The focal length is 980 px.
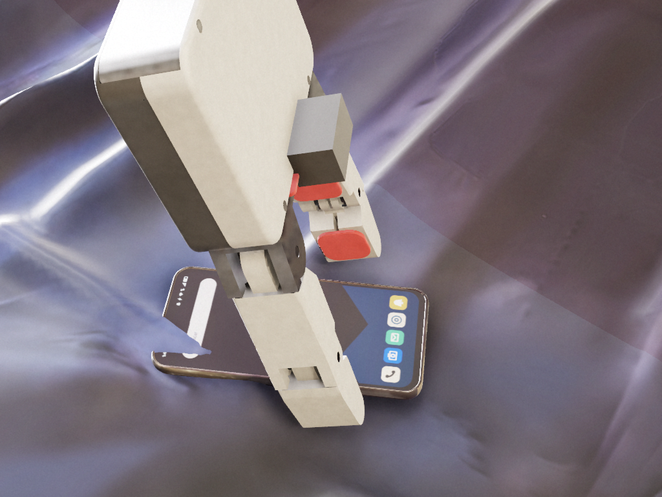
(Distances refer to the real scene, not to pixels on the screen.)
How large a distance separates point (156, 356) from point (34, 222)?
0.154 meters

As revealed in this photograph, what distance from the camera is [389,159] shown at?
726 millimetres

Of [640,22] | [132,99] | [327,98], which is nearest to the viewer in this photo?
[132,99]

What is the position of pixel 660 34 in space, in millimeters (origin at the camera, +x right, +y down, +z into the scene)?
(281, -182, 834)

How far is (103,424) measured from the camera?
0.580 metres

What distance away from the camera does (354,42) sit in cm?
82.7

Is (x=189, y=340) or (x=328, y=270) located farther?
(x=328, y=270)

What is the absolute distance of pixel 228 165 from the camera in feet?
1.319

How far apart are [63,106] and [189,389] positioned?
0.887 feet

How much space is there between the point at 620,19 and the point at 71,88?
46.4cm

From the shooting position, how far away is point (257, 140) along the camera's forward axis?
1.418 feet

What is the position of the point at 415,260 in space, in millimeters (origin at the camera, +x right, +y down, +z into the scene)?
(58, 8, 672)

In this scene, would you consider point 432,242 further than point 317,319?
Yes

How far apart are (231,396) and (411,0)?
0.431m

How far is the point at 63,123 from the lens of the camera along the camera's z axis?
745 mm

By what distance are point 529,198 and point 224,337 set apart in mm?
251

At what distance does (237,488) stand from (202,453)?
0.105 feet

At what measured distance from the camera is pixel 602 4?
84.6 cm

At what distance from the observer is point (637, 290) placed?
65.6cm

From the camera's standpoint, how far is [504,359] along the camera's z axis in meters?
0.622

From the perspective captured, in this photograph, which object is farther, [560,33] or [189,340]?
[560,33]

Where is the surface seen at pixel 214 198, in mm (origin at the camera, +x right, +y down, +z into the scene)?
(-50, -21, 419)

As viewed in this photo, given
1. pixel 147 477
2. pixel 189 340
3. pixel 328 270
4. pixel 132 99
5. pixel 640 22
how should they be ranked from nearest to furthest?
1. pixel 132 99
2. pixel 147 477
3. pixel 189 340
4. pixel 328 270
5. pixel 640 22
